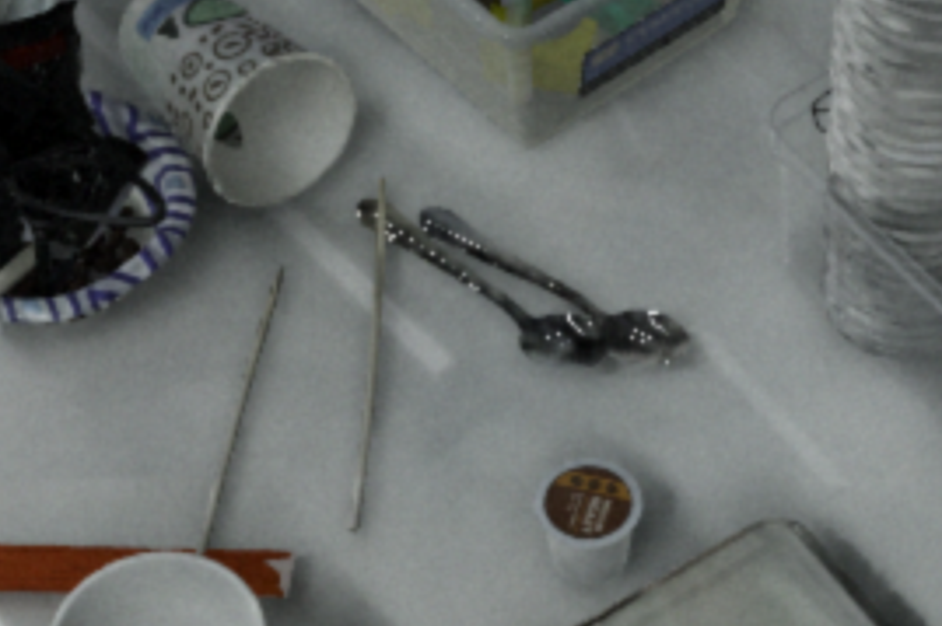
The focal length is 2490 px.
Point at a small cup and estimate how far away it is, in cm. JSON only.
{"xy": [593, 512], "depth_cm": 116.2}
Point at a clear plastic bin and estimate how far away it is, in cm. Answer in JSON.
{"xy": [530, 71], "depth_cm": 126.4}
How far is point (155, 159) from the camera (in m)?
1.274
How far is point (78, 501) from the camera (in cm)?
120.6
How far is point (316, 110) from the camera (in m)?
1.314
